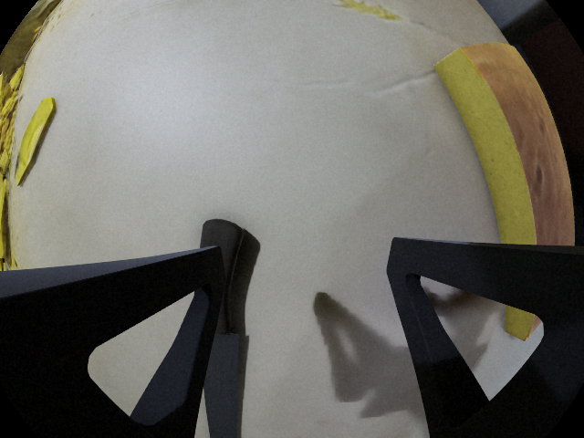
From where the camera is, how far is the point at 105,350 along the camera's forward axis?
0.466 ft

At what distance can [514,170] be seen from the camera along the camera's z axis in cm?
10.5

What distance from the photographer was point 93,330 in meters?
0.020

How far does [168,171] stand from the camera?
134mm

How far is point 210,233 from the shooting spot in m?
0.120

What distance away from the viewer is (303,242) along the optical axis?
13.8 cm

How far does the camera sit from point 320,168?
13.6 centimetres

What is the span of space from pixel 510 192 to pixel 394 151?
0.099m

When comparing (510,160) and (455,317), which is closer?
(510,160)

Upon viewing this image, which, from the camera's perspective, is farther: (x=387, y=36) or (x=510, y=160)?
(x=387, y=36)

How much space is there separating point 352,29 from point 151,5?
0.624ft

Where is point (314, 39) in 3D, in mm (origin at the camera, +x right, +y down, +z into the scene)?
(16, -127, 129)

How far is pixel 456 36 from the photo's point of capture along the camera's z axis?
0.129 m

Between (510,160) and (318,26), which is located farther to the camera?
(318,26)

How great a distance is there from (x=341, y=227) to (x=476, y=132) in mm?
130

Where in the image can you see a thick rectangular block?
[505,114]

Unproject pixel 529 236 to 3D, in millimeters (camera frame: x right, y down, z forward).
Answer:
(177, 13, 106)

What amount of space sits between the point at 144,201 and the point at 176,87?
8.3cm
